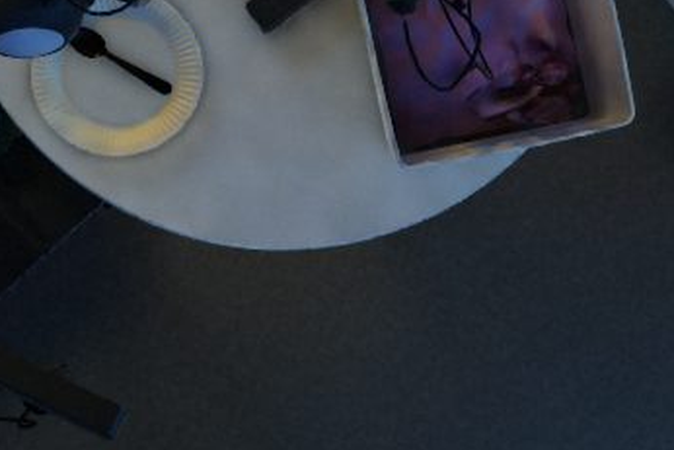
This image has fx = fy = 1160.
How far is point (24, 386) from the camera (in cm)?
116.0
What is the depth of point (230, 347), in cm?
261.7
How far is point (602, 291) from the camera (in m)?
2.634
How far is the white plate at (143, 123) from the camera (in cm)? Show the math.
Actual size ≈ 22.5 cm
Opposite edges: (35, 102), (202, 61)
Size in the image = sqrt((202 - 35)^2 + (102 - 61)^2) = 172 px
Depth = focal length * actual size / size in the image = 1160 * 22.5 / 172 = 151.7 cm
